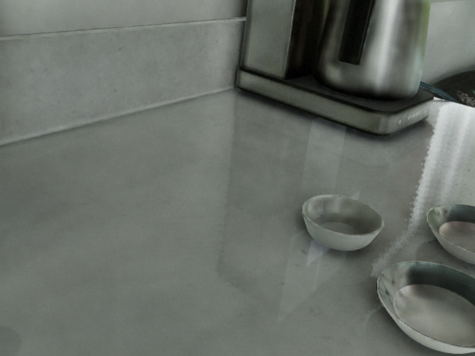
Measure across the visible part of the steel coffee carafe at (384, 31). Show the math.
Real size ≈ 13.9 cm
Opposite edges: (324, 23), (426, 38)
Size in pixels = √((426 - 324)² + (38 - 23)²) = 103 px
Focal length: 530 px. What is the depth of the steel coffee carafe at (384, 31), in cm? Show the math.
Distance from the camera = focal length · real size / size in pixels = 530 · 13.9 / 103 = 71.5 cm
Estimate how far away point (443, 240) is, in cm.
42.9
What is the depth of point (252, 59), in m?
0.775
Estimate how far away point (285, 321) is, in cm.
34.0
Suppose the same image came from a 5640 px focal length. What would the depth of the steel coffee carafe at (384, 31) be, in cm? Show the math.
Distance from the camera = focal length · real size / size in pixels = 5640 · 13.9 / 103 = 761.1 cm
